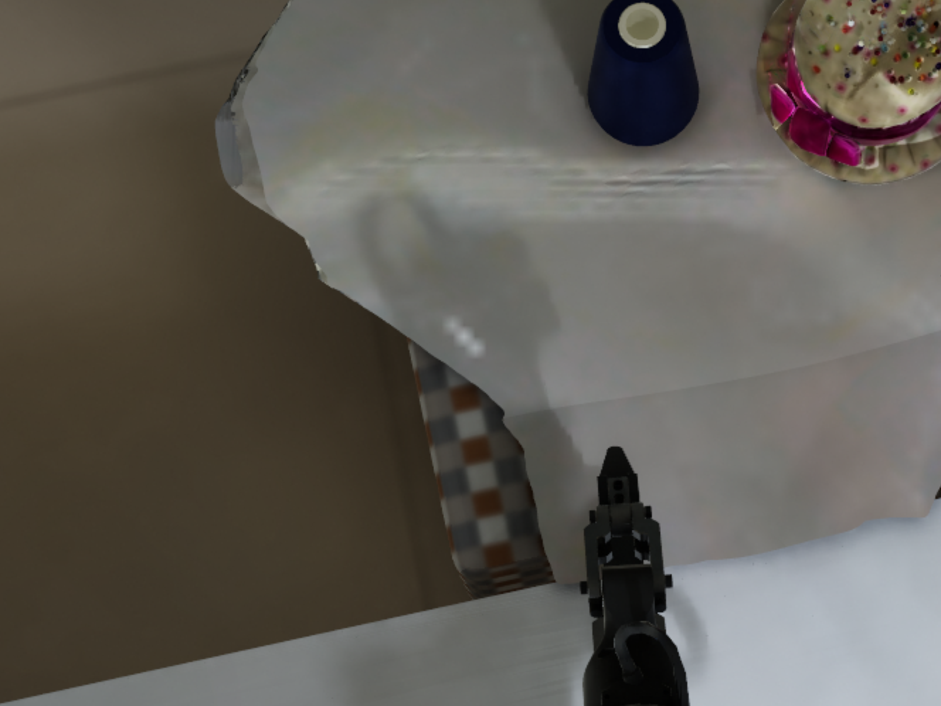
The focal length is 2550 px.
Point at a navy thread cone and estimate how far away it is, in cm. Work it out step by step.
Pixel: (631, 95)
Opposite edges: (590, 67), (694, 67)
Size in the image = 694 - 590 = 104 px
True size ≈ 5.4 cm
Depth = focal length * true size / size in the image = 2550 * 5.4 / 104 = 132.4 cm
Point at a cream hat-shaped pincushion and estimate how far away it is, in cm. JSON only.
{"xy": [887, 73], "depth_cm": 132.3}
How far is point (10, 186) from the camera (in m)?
2.215
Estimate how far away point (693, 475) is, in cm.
137.1
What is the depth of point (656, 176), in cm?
138.8
